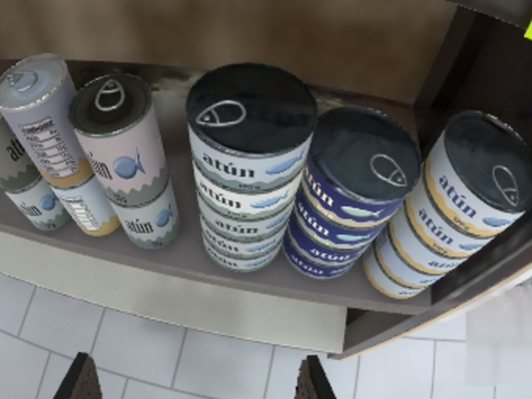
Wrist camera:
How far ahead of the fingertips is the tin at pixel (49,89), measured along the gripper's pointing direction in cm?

14

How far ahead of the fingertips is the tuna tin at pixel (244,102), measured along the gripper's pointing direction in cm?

13

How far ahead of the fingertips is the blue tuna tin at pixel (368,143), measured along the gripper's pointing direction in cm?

15

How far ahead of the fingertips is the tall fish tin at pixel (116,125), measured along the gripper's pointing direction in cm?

13

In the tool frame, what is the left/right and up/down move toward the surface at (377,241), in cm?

right by 16; down by 3

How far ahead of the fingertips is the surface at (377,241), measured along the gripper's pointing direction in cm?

19

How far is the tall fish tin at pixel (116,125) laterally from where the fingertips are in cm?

left by 6

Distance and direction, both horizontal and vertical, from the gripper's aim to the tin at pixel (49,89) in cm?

left by 11; up by 11

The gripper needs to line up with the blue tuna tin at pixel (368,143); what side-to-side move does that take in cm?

right by 12

